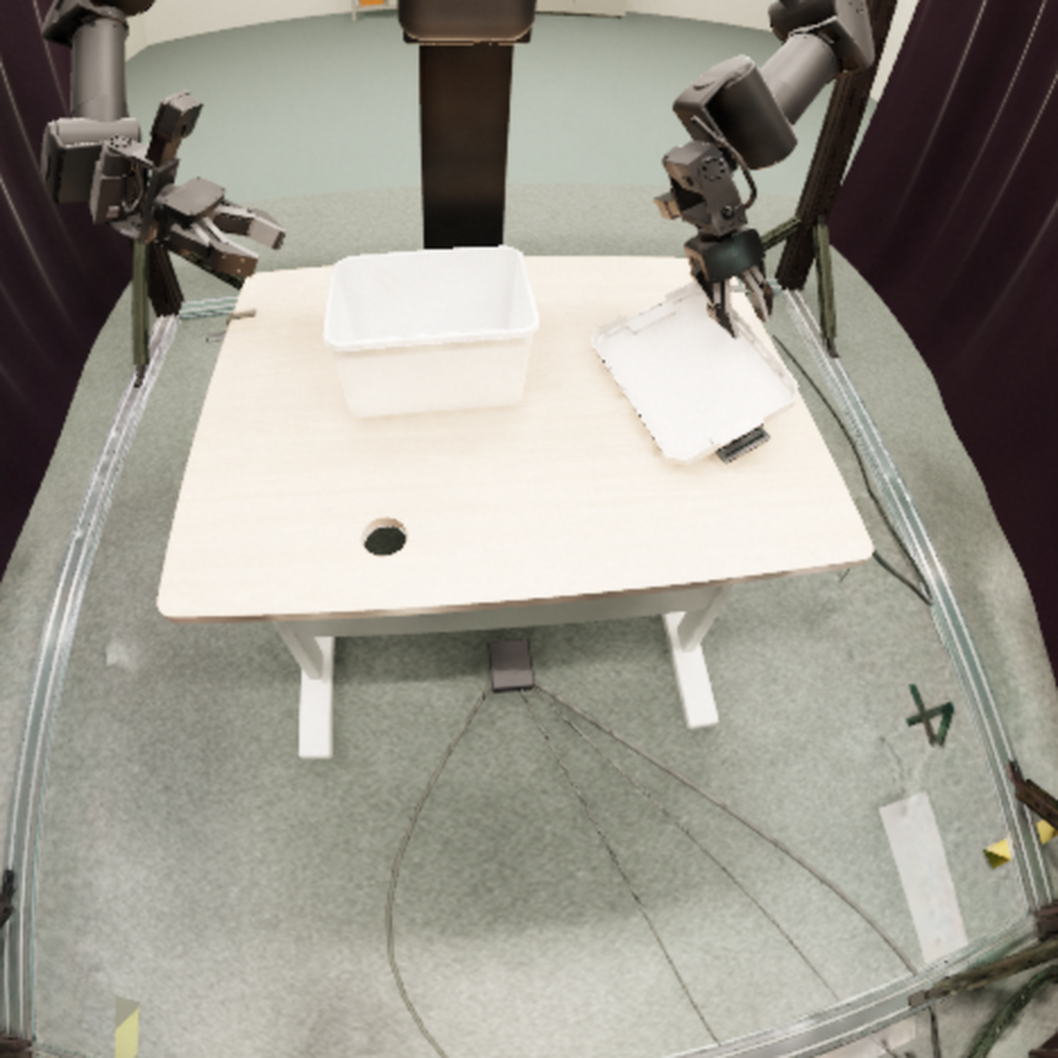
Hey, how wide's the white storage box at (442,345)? Approximately 9.4 inches
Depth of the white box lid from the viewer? Approximately 32.5 inches
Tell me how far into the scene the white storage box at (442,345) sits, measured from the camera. Approximately 27.1 inches
